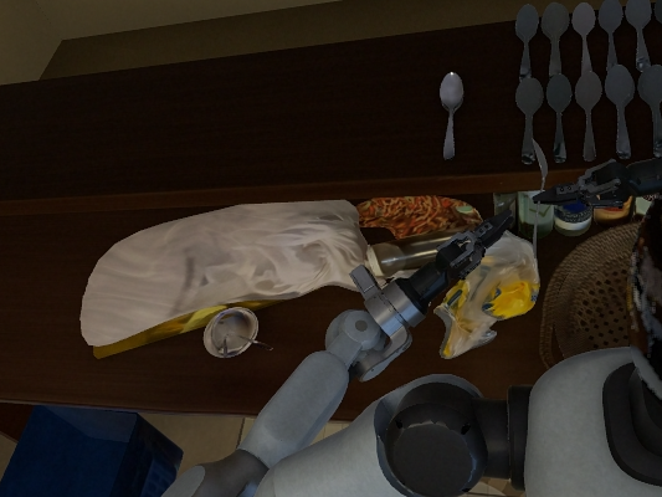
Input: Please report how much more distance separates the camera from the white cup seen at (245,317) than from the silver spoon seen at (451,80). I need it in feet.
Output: Just about 0.7 feet.
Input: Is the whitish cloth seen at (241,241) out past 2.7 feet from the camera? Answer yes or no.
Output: Yes.
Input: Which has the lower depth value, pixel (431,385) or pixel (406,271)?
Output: Pixel (431,385) is closest.
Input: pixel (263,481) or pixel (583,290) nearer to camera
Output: Pixel (263,481) is closer.
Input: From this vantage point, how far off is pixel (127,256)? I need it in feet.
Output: Estimated at 5.1 feet.
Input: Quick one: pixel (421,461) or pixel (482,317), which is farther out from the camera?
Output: It would be pixel (482,317).
